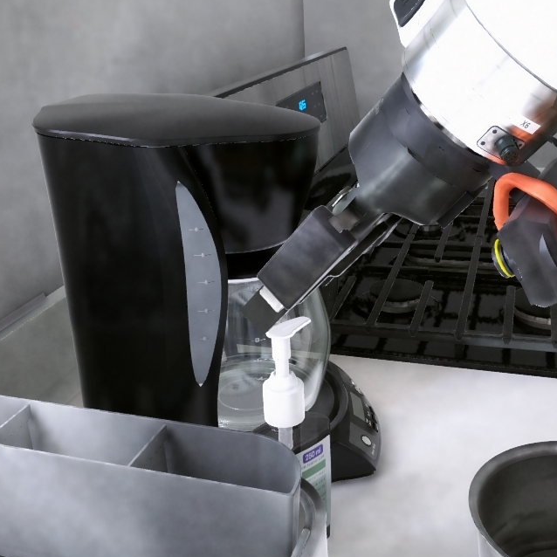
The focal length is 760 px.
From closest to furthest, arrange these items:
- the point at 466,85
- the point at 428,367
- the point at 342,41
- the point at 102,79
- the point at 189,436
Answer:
1. the point at 466,85
2. the point at 189,436
3. the point at 428,367
4. the point at 102,79
5. the point at 342,41

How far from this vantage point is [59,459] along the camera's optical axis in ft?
1.450

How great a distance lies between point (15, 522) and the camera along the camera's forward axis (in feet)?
1.593

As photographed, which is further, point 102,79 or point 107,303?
point 102,79

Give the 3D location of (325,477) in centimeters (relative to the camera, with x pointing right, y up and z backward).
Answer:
(3.4, -14.6, -55.6)

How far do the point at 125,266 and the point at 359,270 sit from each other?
680mm

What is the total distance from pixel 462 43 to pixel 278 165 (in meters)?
0.219

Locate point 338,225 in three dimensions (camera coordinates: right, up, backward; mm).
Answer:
(31, 28, -394)

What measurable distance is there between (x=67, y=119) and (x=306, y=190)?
0.187 m

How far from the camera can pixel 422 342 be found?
0.887 meters

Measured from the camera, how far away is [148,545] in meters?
0.452

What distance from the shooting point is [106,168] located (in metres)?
0.518

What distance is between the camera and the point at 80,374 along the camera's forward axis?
0.610m

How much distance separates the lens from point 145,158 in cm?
50.7

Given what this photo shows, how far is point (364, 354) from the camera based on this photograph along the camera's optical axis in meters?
0.872

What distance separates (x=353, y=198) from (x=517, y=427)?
0.395 meters

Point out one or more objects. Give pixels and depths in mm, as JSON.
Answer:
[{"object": "black coffee maker", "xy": [180, 202], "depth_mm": 523}, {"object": "stove grate", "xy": [407, 331], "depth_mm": 847}]

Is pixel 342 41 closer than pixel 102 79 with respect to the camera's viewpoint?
No
